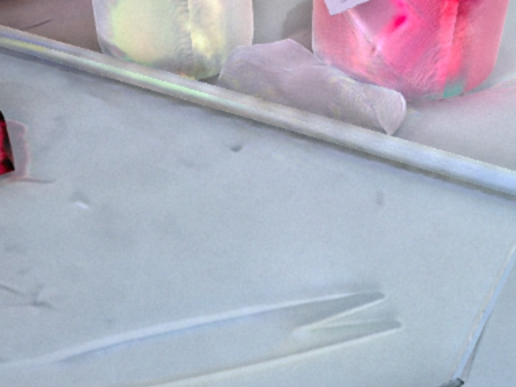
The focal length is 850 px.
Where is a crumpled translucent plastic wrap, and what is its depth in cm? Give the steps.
Location: (287, 59)
Edges: (228, 55), (406, 106)
Span in pixels = √((406 - 228)² + (106 - 55)²) = 185 px
True span ≈ 6.7 cm
Depth = focal length · true span / span in pixels = 850 · 6.7 / 185 = 30.8 cm
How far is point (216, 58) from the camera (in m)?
0.32
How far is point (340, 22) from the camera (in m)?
0.31
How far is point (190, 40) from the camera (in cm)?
30.8
